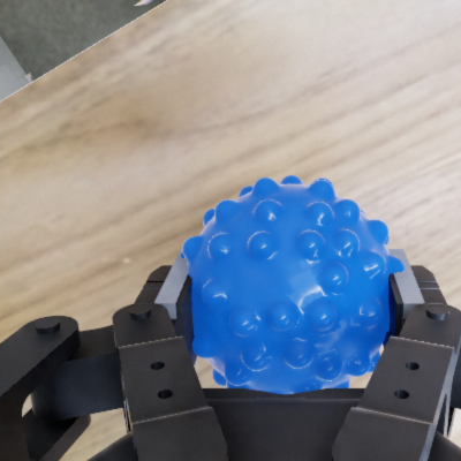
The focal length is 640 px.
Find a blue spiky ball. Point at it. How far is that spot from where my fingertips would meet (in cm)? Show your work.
Where the fingertips would meet: at (292, 285), depth ~ 18.3 cm
Blue spiky ball: at (303, 304), depth ~ 14.8 cm
Ahead = object depth - fingertip depth = 14.8 - 18.3 = -3.5 cm
Right of the fingertips ~ 0.3 cm
Down from the fingertips ~ 0.1 cm
Straight-line distance = sqrt(ahead**2 + right**2 + down**2) = sqrt((-3.5)**2 + 0.3**2 + 0.1**2) = 3.5 cm
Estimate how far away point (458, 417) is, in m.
0.284
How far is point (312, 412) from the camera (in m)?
0.111
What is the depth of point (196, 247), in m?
0.164
